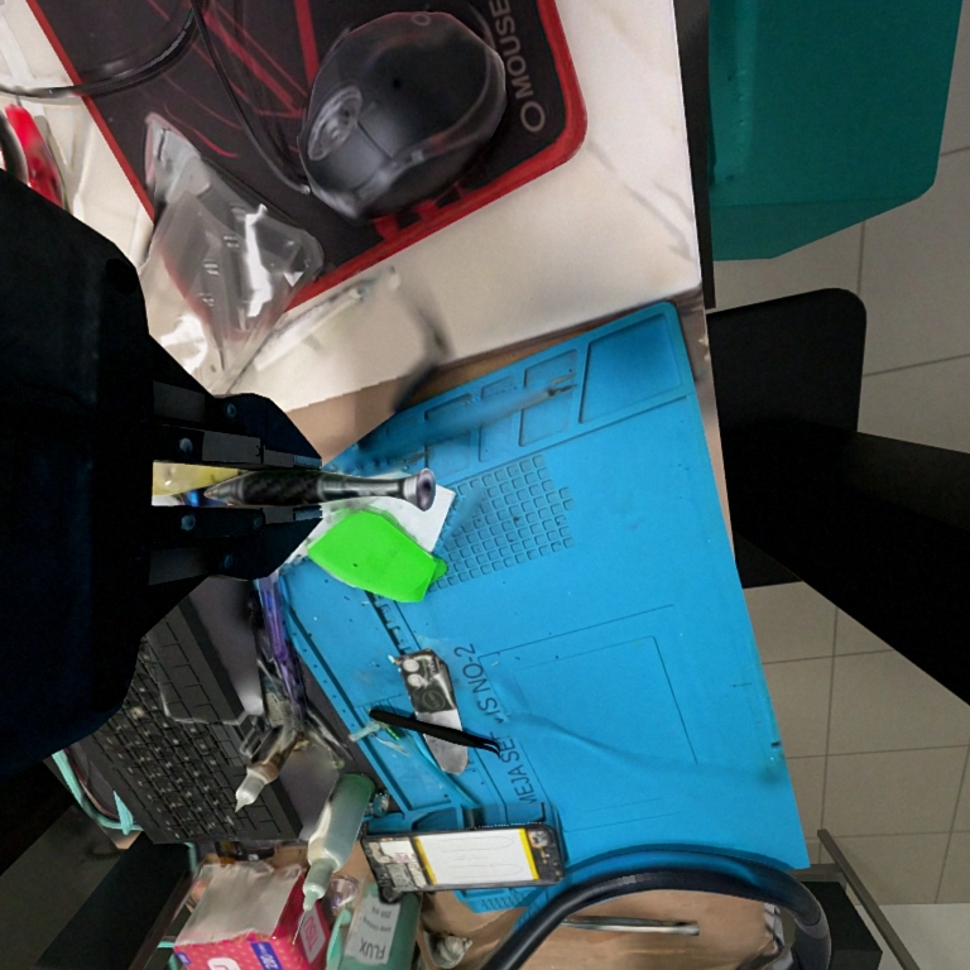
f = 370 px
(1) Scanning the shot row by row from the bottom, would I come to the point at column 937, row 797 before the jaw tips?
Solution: Yes.
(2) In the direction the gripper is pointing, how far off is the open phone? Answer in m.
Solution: That'd be 0.169m.
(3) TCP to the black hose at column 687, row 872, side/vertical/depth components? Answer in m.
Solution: Move 0.232m to the right, 0.297m down and 0.155m forward.
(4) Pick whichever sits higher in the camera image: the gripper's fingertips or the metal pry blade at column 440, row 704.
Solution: The gripper's fingertips are higher in the camera image.
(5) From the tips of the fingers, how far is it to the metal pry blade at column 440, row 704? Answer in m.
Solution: 0.208m, roughly.
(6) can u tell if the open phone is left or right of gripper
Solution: It's right for the open phone.
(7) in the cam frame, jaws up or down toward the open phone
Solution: It's down.
